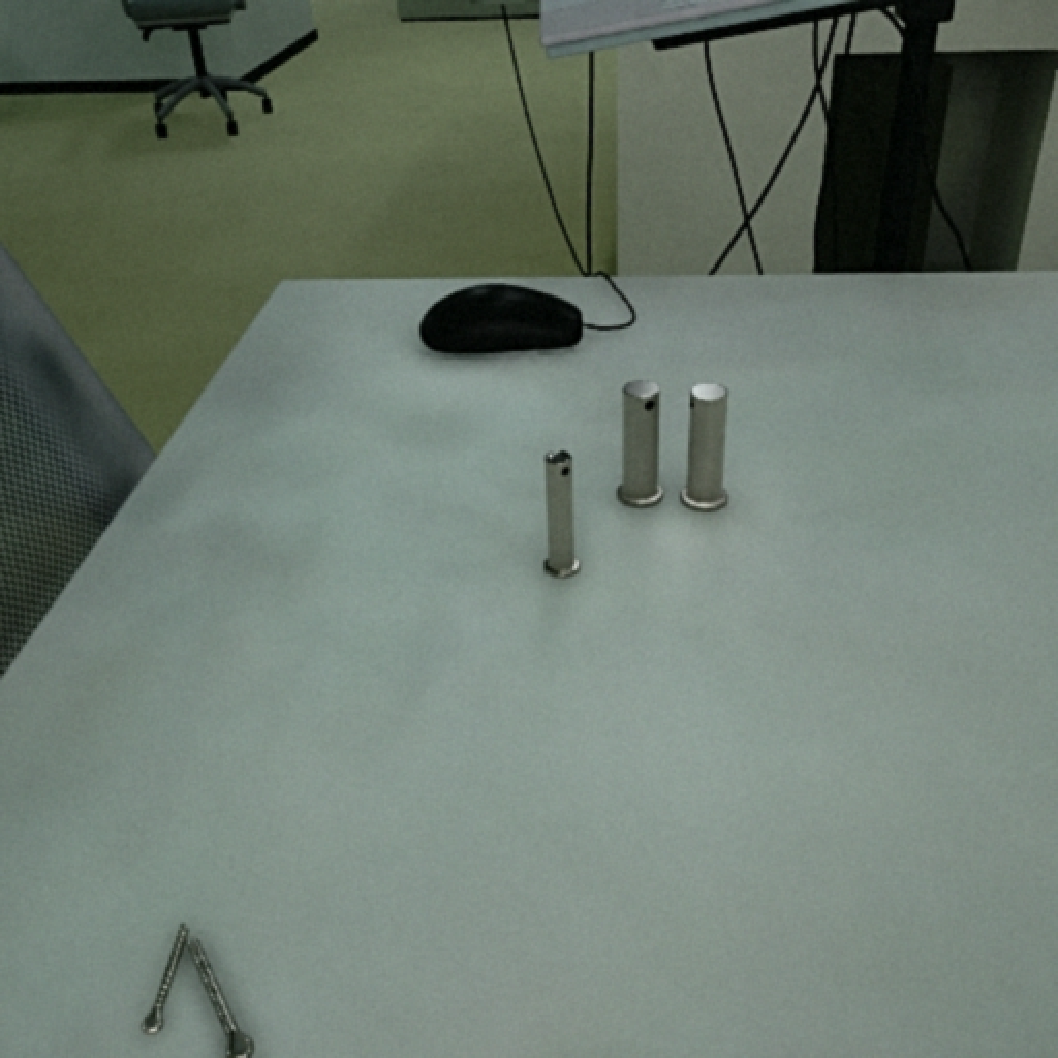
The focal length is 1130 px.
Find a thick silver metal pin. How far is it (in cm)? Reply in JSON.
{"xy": [645, 426], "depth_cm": 56.9}
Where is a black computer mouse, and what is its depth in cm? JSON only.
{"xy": [511, 319], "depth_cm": 74.5}
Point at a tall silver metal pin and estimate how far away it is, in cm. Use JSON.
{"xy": [707, 486], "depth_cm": 58.1}
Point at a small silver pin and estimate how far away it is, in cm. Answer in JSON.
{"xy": [561, 478], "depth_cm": 51.5}
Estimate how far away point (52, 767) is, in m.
0.453
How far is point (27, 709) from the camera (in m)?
0.483
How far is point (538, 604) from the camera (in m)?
0.529
